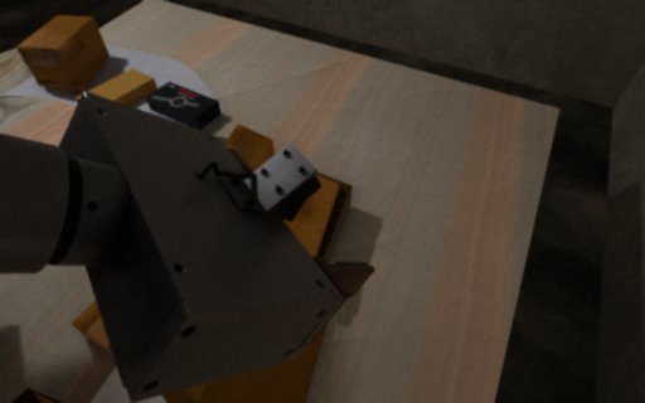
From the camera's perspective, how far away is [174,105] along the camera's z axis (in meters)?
1.070

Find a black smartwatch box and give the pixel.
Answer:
(184, 97)

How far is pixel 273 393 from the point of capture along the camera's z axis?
582 millimetres

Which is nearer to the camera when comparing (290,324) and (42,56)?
(290,324)

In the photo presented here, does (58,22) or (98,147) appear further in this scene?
(58,22)

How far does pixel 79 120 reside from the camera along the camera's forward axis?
0.190 metres

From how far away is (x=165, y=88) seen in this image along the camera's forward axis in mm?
1124

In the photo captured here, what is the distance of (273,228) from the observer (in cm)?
19.4

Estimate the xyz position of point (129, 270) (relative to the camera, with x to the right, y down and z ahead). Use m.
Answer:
(-0.070, 0.025, 0.140)

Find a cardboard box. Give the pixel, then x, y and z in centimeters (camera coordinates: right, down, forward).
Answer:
(340, 214), at (3.8, 2.7, 79.2)

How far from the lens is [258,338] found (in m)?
0.152

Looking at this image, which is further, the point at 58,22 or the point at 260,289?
the point at 58,22

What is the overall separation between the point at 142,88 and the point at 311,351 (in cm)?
93.3

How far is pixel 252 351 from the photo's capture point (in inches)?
6.18

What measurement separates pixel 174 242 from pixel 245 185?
0.078 metres

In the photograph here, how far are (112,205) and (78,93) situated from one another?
1.252 metres

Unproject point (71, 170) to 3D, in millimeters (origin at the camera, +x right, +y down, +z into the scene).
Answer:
(-102, -13, 157)

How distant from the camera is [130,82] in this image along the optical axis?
1.155m
